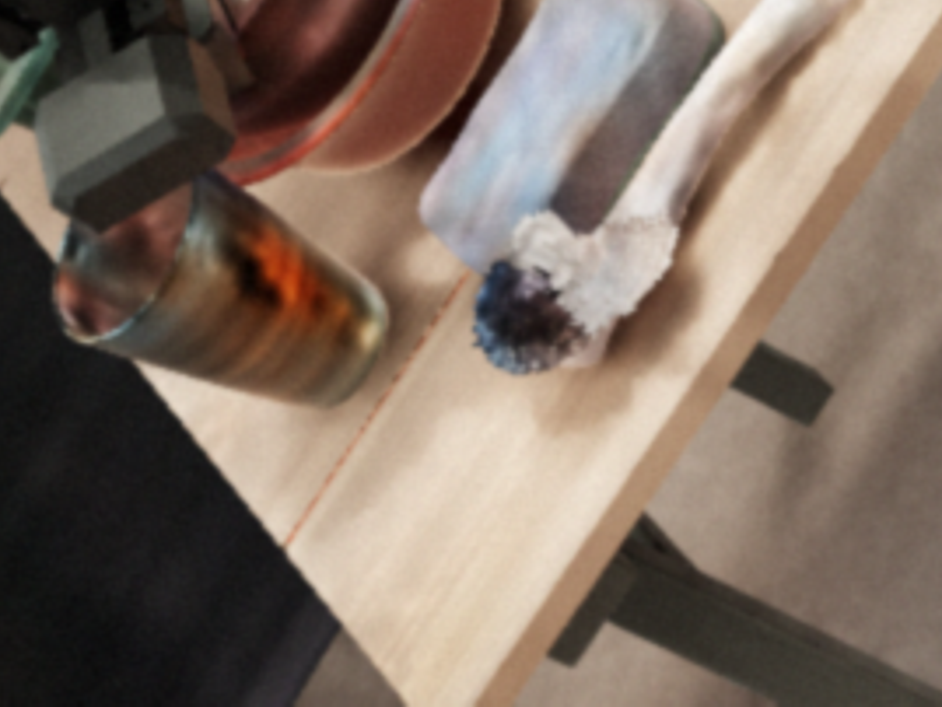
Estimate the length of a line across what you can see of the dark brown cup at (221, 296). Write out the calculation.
Physical size: about 6.5 cm
Edges: (194, 377), (255, 196)
Apparent size = sqrt((255 - 194)^2 + (377 - 196)^2) = 191 px
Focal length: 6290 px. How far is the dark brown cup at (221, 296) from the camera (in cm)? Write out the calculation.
Distance = focal length * physical size / apparent size = 6290 * 6.5 / 191 = 214.1 cm
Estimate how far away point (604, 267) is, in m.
2.026
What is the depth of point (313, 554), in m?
2.137
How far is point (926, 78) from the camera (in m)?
2.009
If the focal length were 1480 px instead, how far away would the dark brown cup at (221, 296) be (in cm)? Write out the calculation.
Distance = focal length * physical size / apparent size = 1480 * 6.5 / 191 = 50.4 cm
